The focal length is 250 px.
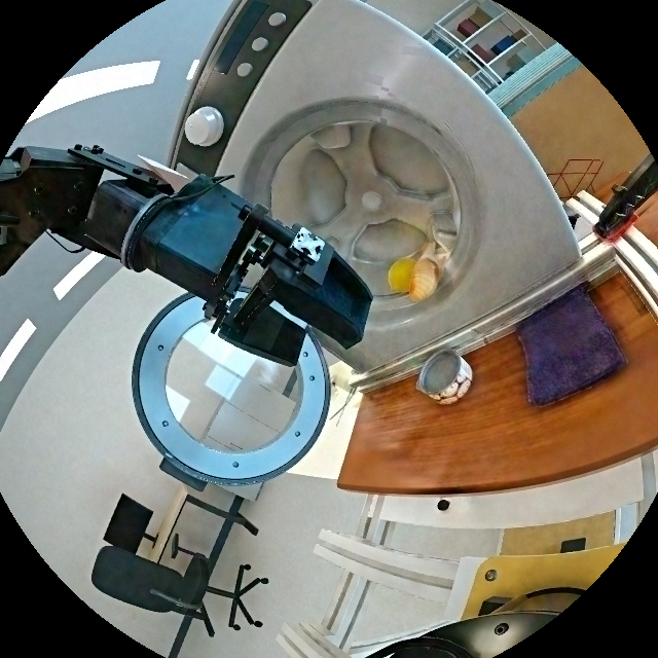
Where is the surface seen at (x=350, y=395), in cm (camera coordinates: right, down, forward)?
(16.9, 53.2, 197.9)

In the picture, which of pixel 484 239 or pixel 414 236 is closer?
pixel 484 239

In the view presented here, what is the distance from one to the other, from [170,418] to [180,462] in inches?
2.00

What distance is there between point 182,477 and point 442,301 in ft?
1.21

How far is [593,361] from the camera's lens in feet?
0.44

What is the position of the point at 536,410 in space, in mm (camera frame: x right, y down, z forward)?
(198, 78, 176)

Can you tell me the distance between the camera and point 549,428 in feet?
0.50

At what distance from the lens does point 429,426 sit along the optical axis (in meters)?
0.29

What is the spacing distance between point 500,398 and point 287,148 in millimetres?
352

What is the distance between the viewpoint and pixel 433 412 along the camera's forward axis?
29.5 centimetres

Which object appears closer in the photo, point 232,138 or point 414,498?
point 232,138

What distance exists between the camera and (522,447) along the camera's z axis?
0.547 feet

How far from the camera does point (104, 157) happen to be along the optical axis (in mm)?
68

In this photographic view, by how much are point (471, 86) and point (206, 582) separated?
2.10 meters

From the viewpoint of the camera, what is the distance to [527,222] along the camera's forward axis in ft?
0.56

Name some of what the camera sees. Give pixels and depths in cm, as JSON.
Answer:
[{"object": "dark purple towel", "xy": [574, 356], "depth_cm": 15.6}, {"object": "washing machine dial", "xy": [199, 133], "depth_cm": 19.0}, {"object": "beige tapered cylinder", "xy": [429, 275], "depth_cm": 25.4}]

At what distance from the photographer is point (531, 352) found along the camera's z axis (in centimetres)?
20.6

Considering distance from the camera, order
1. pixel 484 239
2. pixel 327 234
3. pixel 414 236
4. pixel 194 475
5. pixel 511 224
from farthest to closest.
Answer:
pixel 327 234
pixel 414 236
pixel 194 475
pixel 484 239
pixel 511 224
